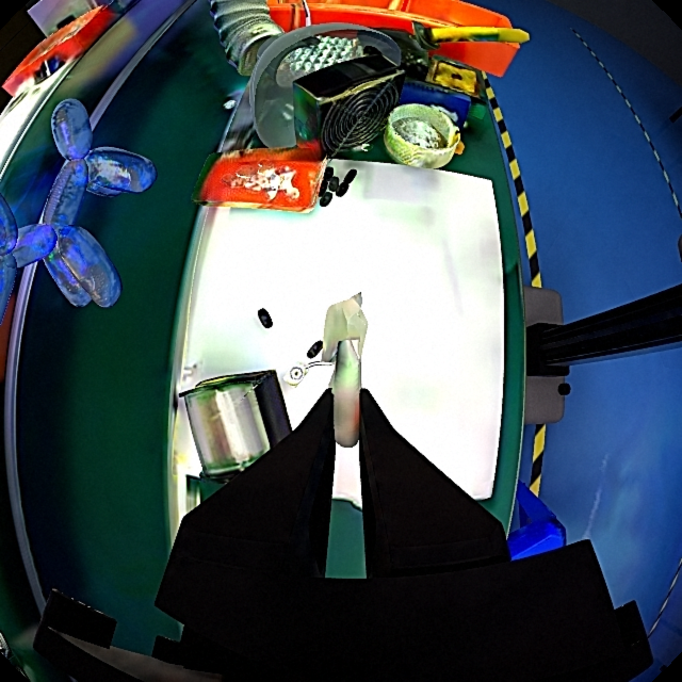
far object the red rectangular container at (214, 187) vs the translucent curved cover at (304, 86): the red rectangular container
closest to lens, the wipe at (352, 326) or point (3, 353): the wipe at (352, 326)
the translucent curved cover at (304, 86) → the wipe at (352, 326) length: 10.9 in
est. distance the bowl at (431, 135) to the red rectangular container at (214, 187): 10.5 in
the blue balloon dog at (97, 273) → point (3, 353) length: 11.8 in
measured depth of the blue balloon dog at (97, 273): 10.6 in
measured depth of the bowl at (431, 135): 12.4 in
